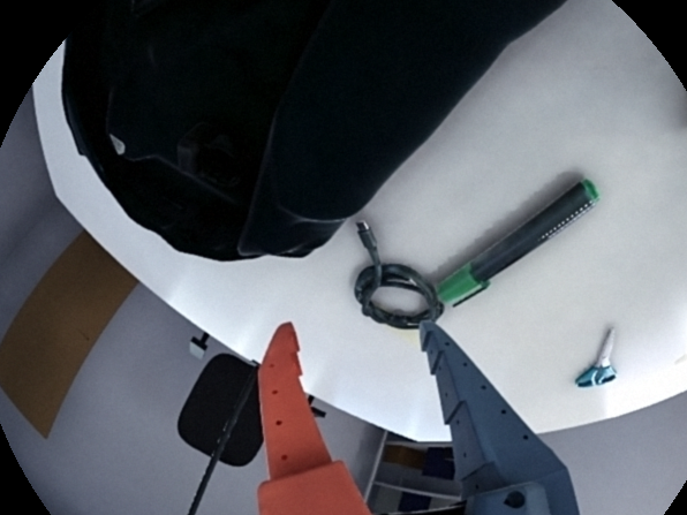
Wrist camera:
Which is more near to the fingers, the black bike light or the coiled dark cable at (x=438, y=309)?
the coiled dark cable
How far across, left or right, is the surface at (x=345, y=356) from the jaws? Report lengths in mm.
26 millimeters to the left
Left/right offset of the blue handled scissors with respect to the end effector? Report lengths in mm.
250 millimeters to the right
Compute the distance along the gripper's forward axis from the finger tips to the blue handled scissors. Report lengths in mm.
29 millimeters
Must the end effector translate rightward to align with the surface at (x=431, y=168)?
yep
What is the distance that the fingertips are from the surface at (x=595, y=107)? Report lengths in mm.
152 millimeters
In the direction the gripper is pointing, how far off is the surface at (x=345, y=356)? Report lengths in mm.
148 millimeters
